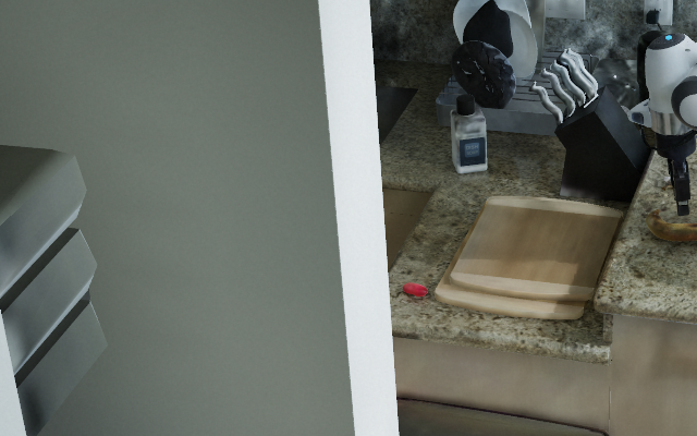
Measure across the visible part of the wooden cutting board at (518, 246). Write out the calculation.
True span ≈ 29.2 cm
Endpoints: (468, 239), (606, 259)
Span in pixels = √((606 - 468)² + (259 - 239)²) = 139 px
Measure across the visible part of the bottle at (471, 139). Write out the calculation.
True span ≈ 7.9 cm
Endpoints: (452, 140), (486, 139)
Span in pixels = √((486 - 452)² + (140 - 139)²) = 34 px
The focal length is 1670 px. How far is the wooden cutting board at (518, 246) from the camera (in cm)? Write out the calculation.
Depth = focal length · true span / span in pixels = 1670 · 29.2 / 139 = 350.8 cm
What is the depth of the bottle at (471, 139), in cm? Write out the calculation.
Depth = focal length · true span / span in pixels = 1670 · 7.9 / 34 = 388.0 cm
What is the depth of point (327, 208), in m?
1.596
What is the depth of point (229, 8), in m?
1.521
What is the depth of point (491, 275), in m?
3.351
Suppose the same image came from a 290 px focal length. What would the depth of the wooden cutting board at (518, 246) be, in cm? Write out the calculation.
Depth = focal length · true span / span in pixels = 290 · 29.2 / 139 = 60.9 cm
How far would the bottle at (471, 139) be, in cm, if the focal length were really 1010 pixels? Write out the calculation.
Depth = focal length · true span / span in pixels = 1010 · 7.9 / 34 = 234.7 cm
